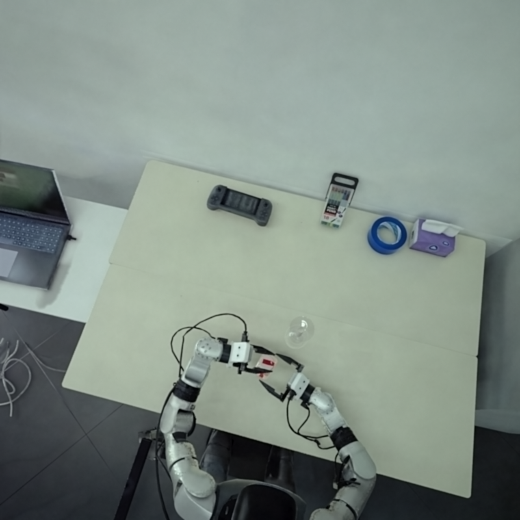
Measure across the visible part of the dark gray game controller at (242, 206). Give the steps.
Actual span ≈ 21.4 cm
Opposite edges: (209, 195), (270, 215)
Span in the image = √((270 - 209)² + (215 - 195)²) = 64 px
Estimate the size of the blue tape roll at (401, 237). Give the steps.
Actual span ≈ 12.8 cm
Opposite edges: (373, 249), (400, 221)
Span in the image = √((400 - 373)² + (249 - 221)²) = 39 px
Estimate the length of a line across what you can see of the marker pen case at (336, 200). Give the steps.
Actual span ≈ 8.5 cm
Opposite edges: (325, 197), (350, 204)
Span in the image = √((350 - 325)² + (204 - 197)²) = 26 px
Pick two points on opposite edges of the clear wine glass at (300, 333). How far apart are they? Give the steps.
Actual span ≈ 6.3 cm
Opposite edges: (290, 323), (307, 340)
Span in the image = √((307 - 290)² + (340 - 323)²) = 24 px
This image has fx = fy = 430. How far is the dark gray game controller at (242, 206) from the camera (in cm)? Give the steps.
Depth = focal length · actual span / span in the image = 430 · 21.4 / 64 = 143.8 cm
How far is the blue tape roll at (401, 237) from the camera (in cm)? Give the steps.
Depth = focal length · actual span / span in the image = 430 · 12.8 / 39 = 141.1 cm
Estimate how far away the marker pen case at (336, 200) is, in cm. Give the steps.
Depth = focal length · actual span / span in the image = 430 · 8.5 / 26 = 140.6 cm
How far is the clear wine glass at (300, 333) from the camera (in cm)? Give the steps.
Depth = focal length · actual span / span in the image = 430 · 6.3 / 24 = 112.9 cm
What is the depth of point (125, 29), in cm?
98.9
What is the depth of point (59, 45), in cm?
109.5
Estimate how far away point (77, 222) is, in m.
1.593
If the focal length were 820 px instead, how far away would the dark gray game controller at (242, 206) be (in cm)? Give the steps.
Depth = focal length · actual span / span in the image = 820 · 21.4 / 64 = 274.2 cm
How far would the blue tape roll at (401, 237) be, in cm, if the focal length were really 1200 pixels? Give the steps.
Depth = focal length · actual span / span in the image = 1200 · 12.8 / 39 = 393.8 cm
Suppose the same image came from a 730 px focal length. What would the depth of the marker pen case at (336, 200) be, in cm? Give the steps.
Depth = focal length · actual span / span in the image = 730 · 8.5 / 26 = 238.7 cm
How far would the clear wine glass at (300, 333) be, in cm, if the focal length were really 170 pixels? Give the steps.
Depth = focal length · actual span / span in the image = 170 · 6.3 / 24 = 44.6 cm
